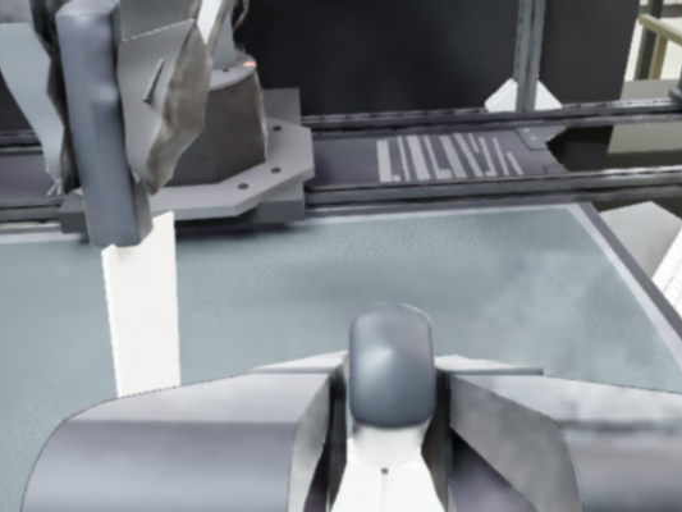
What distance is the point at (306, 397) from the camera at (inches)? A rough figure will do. approximately 3 in
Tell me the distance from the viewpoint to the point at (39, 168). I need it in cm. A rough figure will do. approximately 69 cm
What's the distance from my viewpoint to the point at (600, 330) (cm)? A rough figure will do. approximately 45 cm
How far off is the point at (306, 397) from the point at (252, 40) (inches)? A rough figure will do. approximately 29 in
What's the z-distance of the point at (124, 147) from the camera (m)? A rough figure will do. approximately 0.15 m
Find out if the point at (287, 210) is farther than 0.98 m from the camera nope
